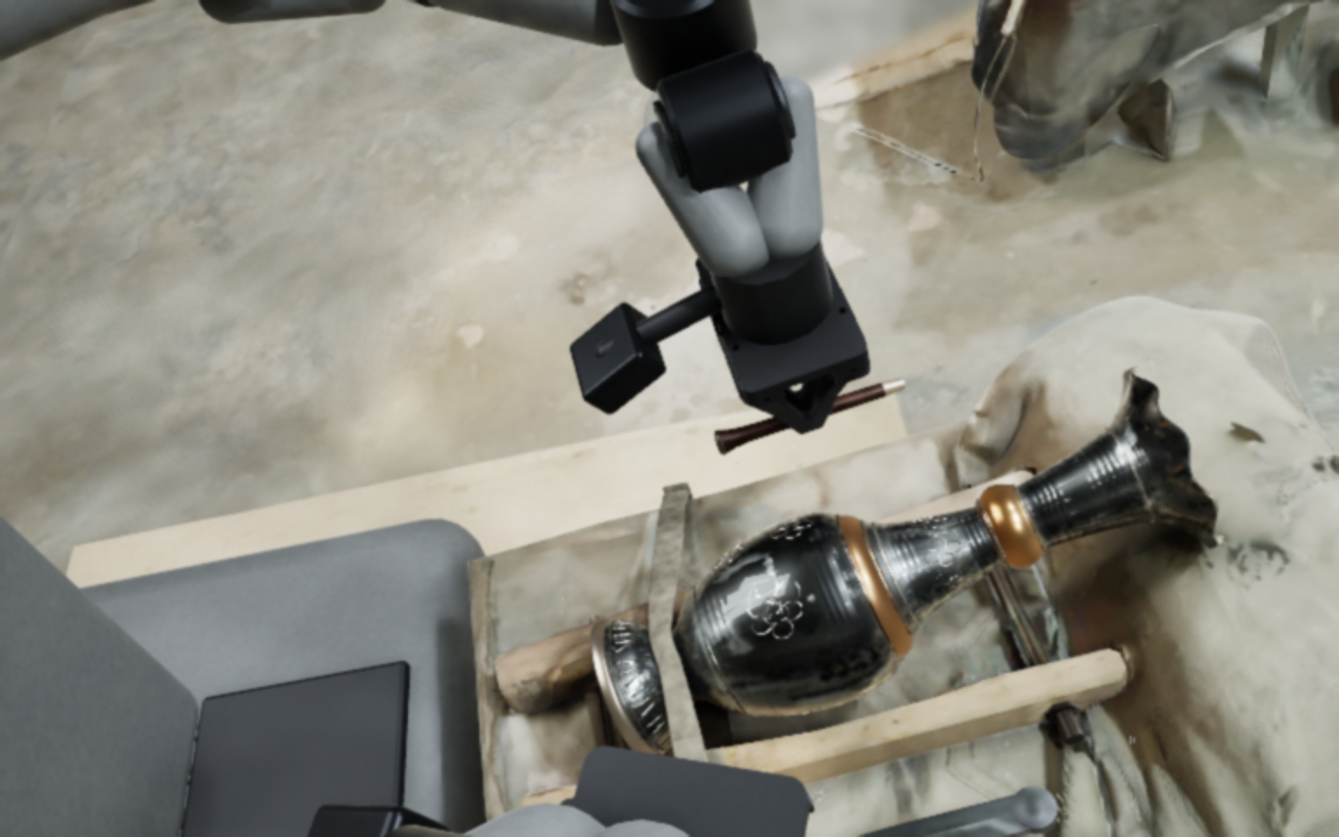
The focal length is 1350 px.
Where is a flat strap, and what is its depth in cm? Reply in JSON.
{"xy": [679, 703], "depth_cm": 67.9}
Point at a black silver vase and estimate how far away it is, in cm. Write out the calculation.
Position in the image: (834, 607)
Opposite edges: (681, 665), (1190, 450)
Apparent span = √((1190 − 681)² + (665 − 450)²) = 553 px
Physical span ≈ 26.3 cm
Depth = focal length × physical span ÷ apparent span = 1350 × 26.3 ÷ 553 = 64.2 cm
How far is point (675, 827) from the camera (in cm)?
32.0
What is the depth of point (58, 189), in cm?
169.8
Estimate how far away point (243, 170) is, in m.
1.636
